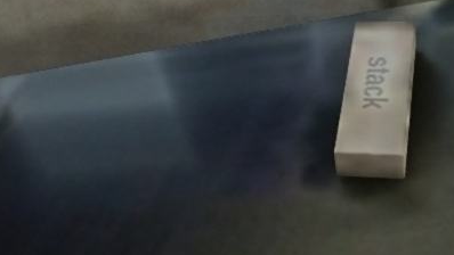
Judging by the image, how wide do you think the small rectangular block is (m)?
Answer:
Around 0.026 meters.
